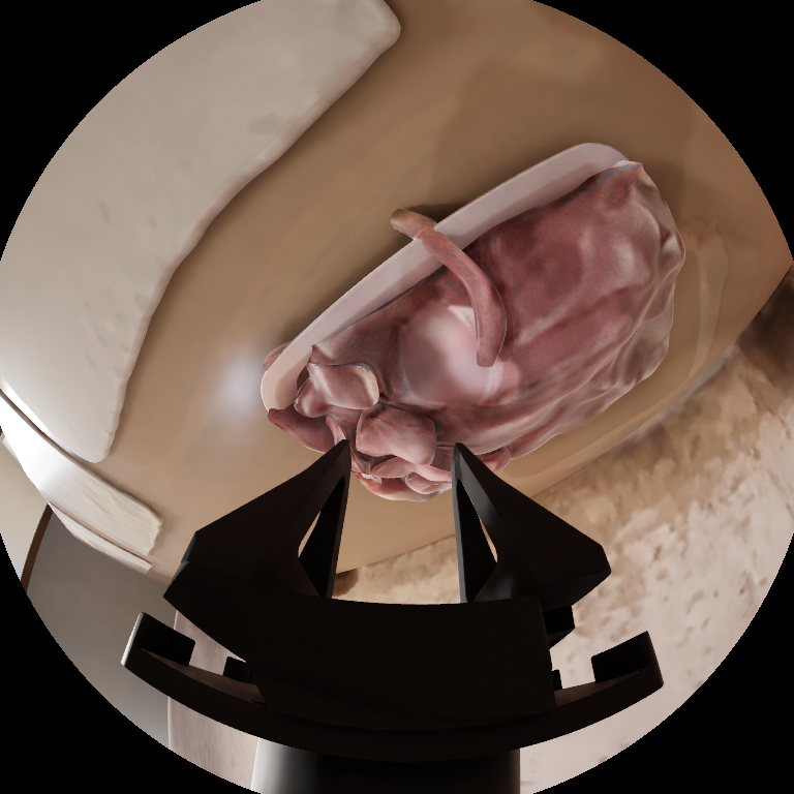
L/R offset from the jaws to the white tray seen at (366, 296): Left 13 mm.
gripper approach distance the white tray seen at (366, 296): 12 mm.
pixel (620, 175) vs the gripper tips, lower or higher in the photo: Higher.
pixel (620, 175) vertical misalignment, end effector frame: Up 120 mm.
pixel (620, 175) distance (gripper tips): 145 mm.
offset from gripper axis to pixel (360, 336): Left 17 mm / up 44 mm.
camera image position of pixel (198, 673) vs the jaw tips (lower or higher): Lower.
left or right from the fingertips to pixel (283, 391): Left.
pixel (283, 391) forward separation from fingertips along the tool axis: 18 mm.
